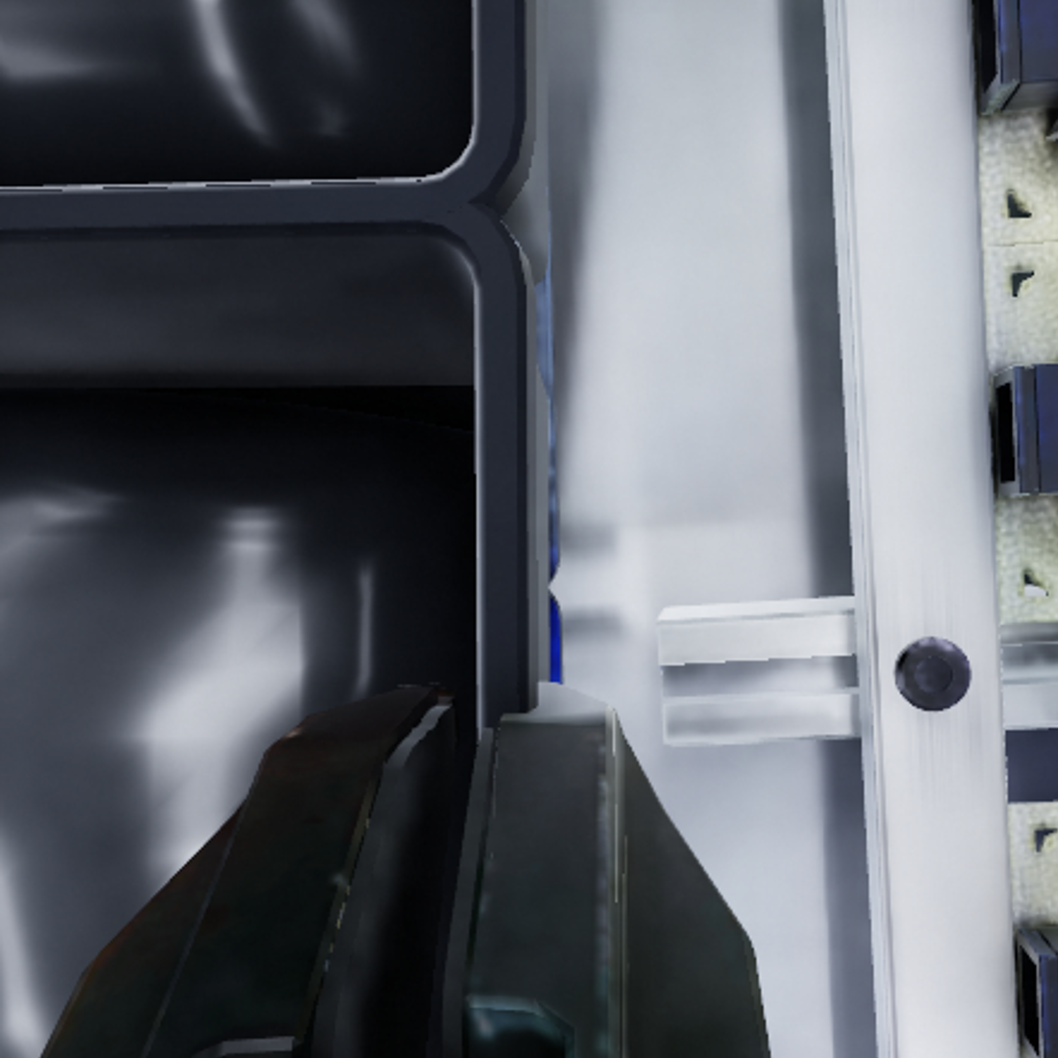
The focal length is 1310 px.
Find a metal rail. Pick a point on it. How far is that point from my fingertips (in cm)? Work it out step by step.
Where the fingertips would meet: at (495, 709), depth ≈ 11.3 cm
Metal rail: at (901, 341), depth ≈ 22.6 cm
Forward = object depth - fingertip depth = 22.6 - 11.3 = 11.3 cm
Right of the fingertips ≈ 6.0 cm
Down from the fingertips ≈ -5.5 cm
Total distance = √(forward² + right² + down²) = √(11.3² + 6.0² + (-5.5)²) = 13.9 cm
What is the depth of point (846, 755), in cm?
29.3
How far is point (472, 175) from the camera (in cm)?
8.4
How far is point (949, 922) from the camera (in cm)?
23.2
